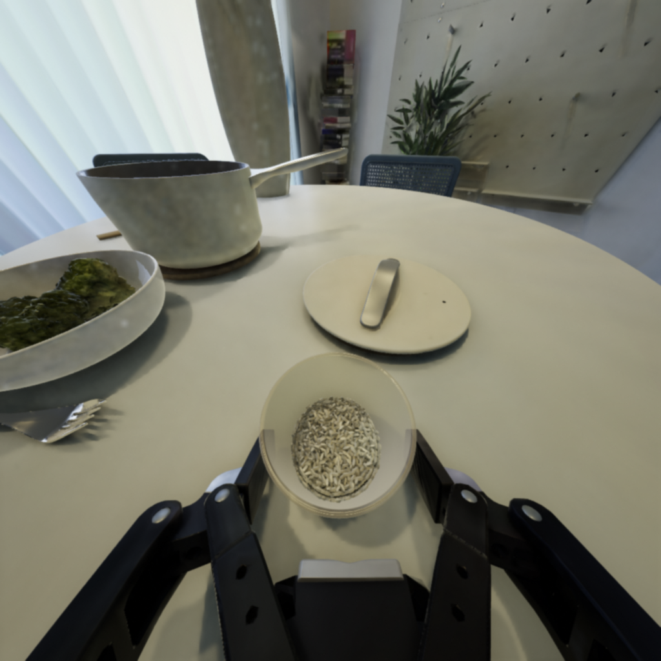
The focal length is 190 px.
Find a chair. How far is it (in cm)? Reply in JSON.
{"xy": [455, 164], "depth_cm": 84.6}
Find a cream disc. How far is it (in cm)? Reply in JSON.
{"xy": [401, 326], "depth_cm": 19.5}
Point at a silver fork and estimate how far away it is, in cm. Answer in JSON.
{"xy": [54, 418], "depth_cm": 14.5}
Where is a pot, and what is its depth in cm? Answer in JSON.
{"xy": [184, 222], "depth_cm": 23.2}
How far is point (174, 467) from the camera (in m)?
0.126
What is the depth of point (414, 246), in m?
0.374
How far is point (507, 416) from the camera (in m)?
0.149
